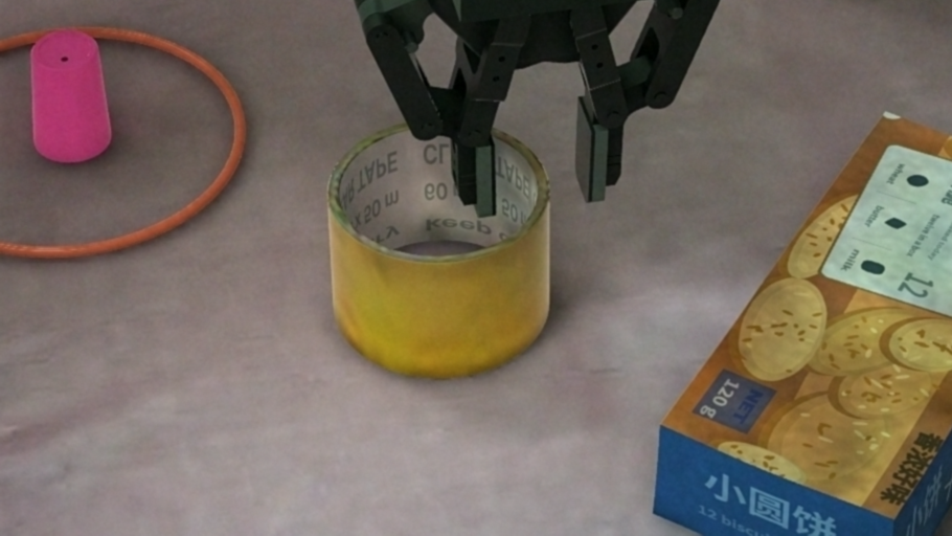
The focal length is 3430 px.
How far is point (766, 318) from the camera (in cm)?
126.8
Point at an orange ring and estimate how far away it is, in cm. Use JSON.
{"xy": [218, 79], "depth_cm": 144.3}
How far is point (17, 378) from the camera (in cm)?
131.4
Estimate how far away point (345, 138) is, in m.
1.42
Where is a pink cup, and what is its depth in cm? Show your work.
Position in the image: (86, 132)
Endpoints: (67, 30), (73, 162)
Span in the image = sqrt((73 - 67)^2 + (162 - 30)^2) = 132 px
True span: about 5.4 cm
Distance = focal length * true span / span in the image = 3430 * 5.4 / 132 = 140.3 cm
